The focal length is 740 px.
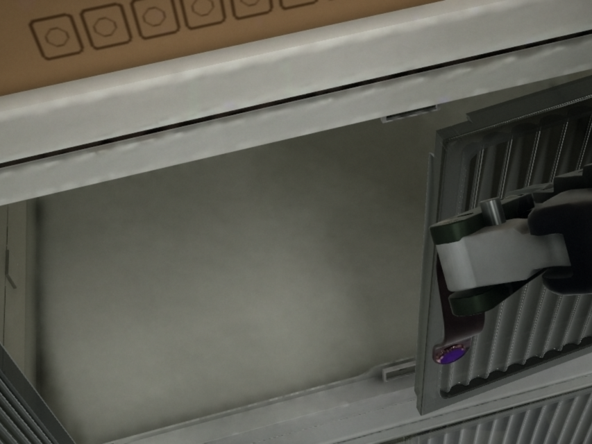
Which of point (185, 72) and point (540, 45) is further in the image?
point (540, 45)

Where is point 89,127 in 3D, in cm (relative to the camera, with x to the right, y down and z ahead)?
(-6.6, -3.0, 23.6)

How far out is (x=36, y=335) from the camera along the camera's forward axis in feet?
1.67

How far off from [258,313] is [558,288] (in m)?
0.35

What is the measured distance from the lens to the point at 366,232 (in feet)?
1.79

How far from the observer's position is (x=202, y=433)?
411mm

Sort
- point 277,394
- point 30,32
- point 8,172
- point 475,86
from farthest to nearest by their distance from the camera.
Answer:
point 277,394 > point 475,86 > point 8,172 > point 30,32

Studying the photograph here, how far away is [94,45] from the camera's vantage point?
0.23 metres

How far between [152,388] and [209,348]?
0.04 meters

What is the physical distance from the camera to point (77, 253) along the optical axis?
1.834 feet

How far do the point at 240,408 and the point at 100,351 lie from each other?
0.432 ft

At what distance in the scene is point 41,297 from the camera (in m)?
0.53

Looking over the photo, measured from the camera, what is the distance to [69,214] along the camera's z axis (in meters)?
0.59

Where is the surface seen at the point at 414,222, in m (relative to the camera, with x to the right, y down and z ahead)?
(0.088, 0.000, 0.549)

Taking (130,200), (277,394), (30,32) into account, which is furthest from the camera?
(130,200)

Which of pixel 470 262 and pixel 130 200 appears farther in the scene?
pixel 130 200

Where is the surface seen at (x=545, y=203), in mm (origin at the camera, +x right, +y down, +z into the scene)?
(61, -4, 181)

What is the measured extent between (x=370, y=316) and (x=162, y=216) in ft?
0.61

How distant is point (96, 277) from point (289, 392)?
0.17 m

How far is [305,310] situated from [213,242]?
95mm

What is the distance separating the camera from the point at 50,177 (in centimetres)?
24.8

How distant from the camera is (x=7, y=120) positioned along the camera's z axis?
8.95 inches
